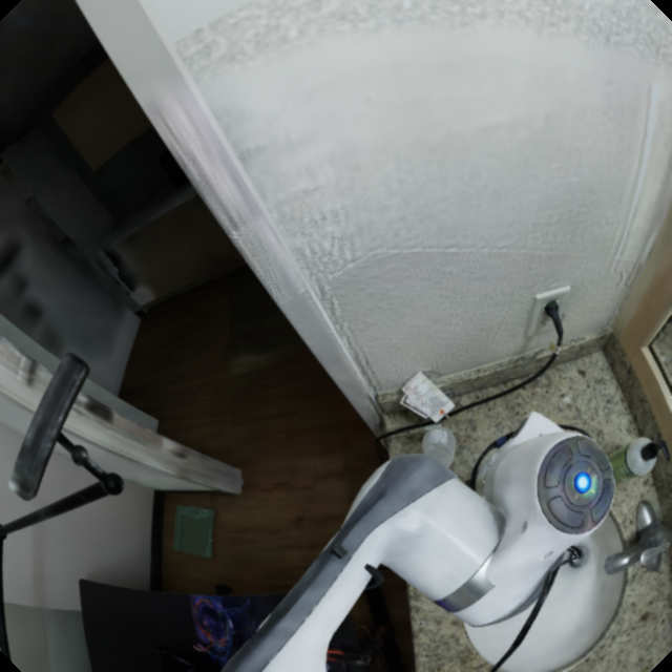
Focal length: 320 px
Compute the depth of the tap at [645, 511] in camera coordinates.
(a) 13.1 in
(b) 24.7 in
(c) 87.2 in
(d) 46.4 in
(a) 13.1 in
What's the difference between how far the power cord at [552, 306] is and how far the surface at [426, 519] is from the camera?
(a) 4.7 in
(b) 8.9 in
(b) 8.9 in
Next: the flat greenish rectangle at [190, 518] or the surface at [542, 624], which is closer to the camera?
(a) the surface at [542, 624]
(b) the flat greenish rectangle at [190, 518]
(a) the surface at [542, 624]
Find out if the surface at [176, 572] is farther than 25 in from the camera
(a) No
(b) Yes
(b) Yes
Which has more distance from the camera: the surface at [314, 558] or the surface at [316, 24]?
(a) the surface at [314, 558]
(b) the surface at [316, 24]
(a) the surface at [314, 558]
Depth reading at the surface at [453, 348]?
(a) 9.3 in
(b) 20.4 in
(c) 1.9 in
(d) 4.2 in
(b) 20.4 in
